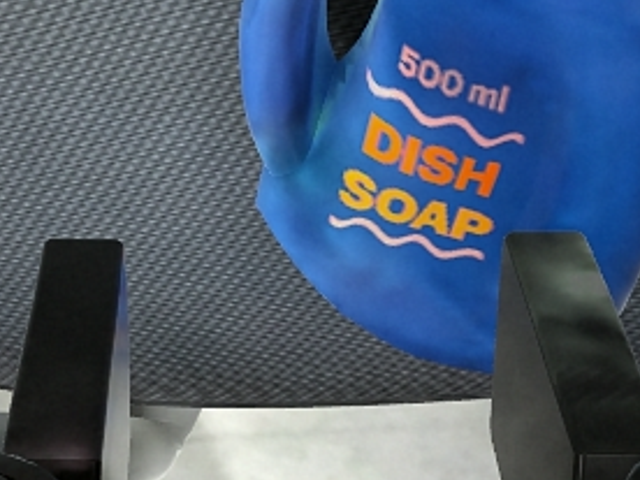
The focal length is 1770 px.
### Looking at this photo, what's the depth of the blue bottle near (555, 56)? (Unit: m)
0.253

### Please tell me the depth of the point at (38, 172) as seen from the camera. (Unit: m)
0.342

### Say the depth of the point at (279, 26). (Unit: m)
0.266

